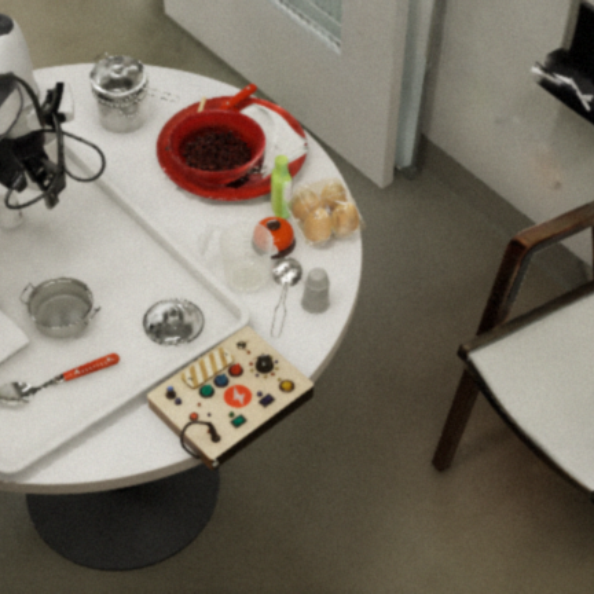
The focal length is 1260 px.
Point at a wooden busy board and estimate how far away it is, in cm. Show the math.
Location: (237, 395)
Endpoints: (176, 435), (283, 356)
Span in pixels = √((283 − 176)² + (435 − 356)²) = 133 px
Physical span ≈ 19.9 cm
Distance = focal length × physical span / span in pixels = 1260 × 19.9 / 133 = 188.5 cm
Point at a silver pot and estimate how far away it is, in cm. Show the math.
Location: (63, 308)
Endpoints: (33, 320), (90, 288)
Span in pixels = √((90 − 33)² + (320 − 288)²) = 65 px
Physical span ≈ 10.0 cm
Distance = focal length × physical span / span in pixels = 1260 × 10.0 / 65 = 193.8 cm
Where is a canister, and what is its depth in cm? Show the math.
Location: (114, 117)
Endpoints: (97, 111), (148, 114)
Span in pixels = √((148 − 97)² + (114 − 111)²) = 51 px
Physical span ≈ 8.8 cm
Distance = focal length × physical span / span in pixels = 1260 × 8.8 / 51 = 217.4 cm
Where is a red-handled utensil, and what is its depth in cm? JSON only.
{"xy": [25, 396], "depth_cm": 183.3}
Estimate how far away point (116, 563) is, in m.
2.470
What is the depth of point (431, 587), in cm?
243.9
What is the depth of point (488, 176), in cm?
298.0
